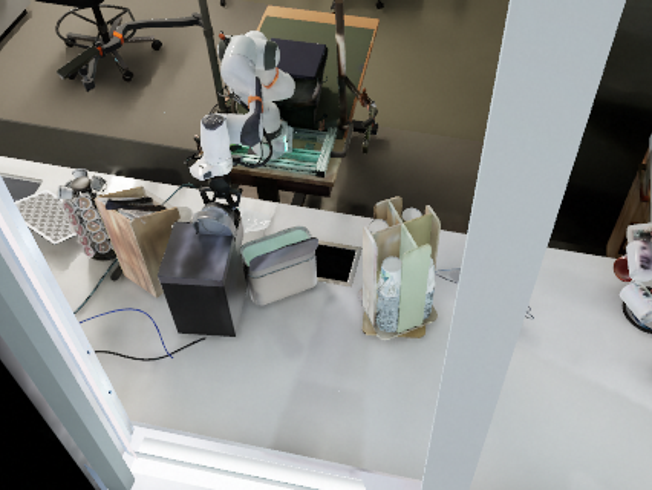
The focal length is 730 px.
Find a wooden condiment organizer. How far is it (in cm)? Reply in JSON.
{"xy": [141, 256], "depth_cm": 239.7}
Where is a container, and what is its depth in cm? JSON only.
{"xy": [280, 274], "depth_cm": 248.2}
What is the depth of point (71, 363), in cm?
171.4
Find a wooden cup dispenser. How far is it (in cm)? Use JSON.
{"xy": [387, 241], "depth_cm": 224.4}
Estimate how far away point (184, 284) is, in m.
2.259
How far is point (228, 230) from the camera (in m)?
2.344
